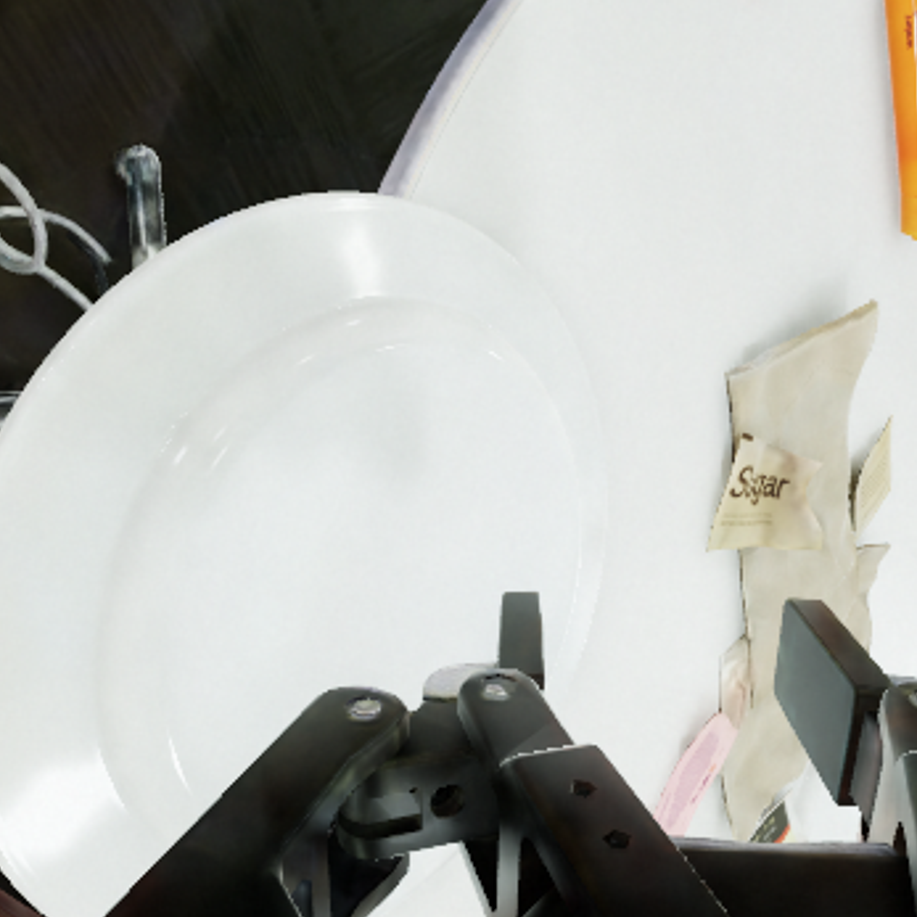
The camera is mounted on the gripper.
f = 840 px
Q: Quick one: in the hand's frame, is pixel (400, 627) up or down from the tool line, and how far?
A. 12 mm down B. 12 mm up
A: A.
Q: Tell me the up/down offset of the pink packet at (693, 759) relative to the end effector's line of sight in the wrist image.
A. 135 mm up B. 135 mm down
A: B.
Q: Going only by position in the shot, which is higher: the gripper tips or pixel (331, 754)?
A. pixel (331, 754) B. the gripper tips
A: B.
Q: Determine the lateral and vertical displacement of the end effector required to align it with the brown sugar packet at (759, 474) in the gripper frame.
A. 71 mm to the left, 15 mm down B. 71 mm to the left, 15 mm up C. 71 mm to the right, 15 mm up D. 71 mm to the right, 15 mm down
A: D.
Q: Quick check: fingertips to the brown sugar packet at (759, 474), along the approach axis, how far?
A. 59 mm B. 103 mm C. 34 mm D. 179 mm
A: D.
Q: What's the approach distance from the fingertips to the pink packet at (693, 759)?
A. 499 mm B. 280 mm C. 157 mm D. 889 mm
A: C.
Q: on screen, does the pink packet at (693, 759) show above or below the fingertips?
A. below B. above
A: A.
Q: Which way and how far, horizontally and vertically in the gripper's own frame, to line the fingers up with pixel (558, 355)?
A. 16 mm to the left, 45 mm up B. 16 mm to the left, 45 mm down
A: A.
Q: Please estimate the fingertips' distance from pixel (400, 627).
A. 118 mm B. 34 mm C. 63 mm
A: C.
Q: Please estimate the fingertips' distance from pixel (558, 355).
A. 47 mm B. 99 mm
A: B.
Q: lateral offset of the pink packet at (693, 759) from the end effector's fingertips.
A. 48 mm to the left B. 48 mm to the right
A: B.
